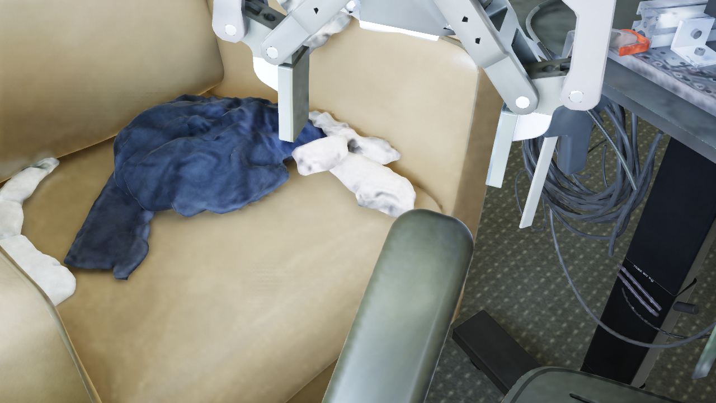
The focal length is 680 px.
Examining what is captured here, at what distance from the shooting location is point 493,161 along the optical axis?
0.275m

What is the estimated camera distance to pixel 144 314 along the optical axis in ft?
2.599

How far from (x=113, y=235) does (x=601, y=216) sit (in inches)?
24.65

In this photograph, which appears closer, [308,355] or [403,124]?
[308,355]

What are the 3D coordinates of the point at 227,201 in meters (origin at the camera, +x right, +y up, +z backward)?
(-0.174, 0.000, -0.907)

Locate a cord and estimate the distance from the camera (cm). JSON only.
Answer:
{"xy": [624, 165], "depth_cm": 73.1}

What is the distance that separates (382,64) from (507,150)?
28.07 inches

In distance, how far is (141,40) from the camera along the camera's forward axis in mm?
1090

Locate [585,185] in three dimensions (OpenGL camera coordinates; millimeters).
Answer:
(591, 41, -1763)

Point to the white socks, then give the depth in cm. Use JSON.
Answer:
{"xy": [390, 190], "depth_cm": 95.2}

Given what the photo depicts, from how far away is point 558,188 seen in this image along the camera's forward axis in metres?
0.884

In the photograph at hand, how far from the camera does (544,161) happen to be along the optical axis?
0.796 metres

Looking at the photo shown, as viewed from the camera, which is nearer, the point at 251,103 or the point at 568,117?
the point at 568,117

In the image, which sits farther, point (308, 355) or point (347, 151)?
point (347, 151)

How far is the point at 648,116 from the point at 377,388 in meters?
0.459

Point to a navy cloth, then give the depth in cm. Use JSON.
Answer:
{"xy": [187, 173], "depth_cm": 90.9}

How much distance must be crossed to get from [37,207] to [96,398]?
447 mm

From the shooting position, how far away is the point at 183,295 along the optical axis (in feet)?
2.670

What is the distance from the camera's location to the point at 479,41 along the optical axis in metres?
0.241

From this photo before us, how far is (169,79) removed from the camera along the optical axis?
1.150m
